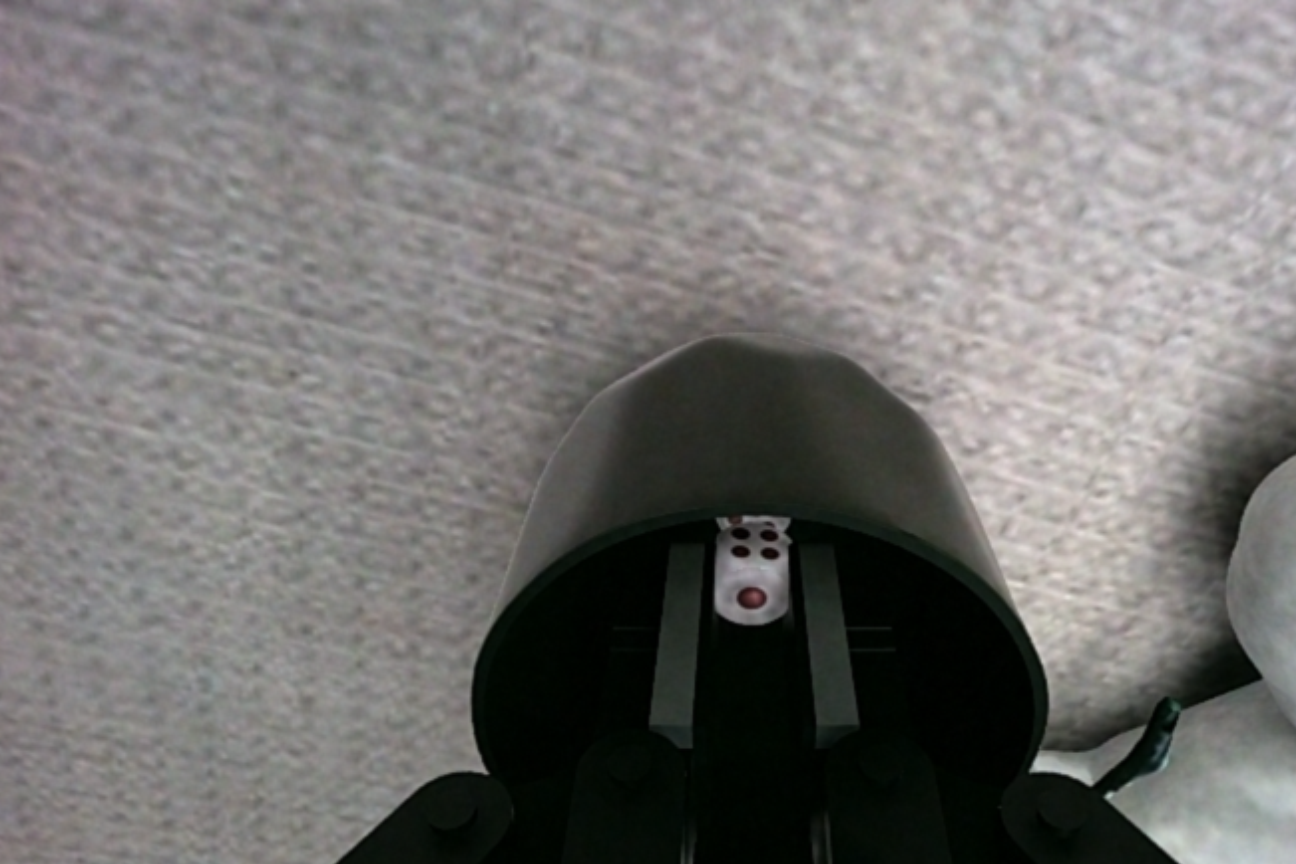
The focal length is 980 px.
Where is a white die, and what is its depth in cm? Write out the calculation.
Pixel: (753, 576)
Endpoints: (753, 521), (753, 624)
Span in pixels = 624 - 521 = 103 px
True span ≈ 1.5 cm
Depth = focal length × true span / span in pixels = 980 × 1.5 / 103 = 14.3 cm
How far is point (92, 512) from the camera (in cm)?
19.2
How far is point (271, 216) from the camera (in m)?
0.159
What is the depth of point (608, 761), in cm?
10.6
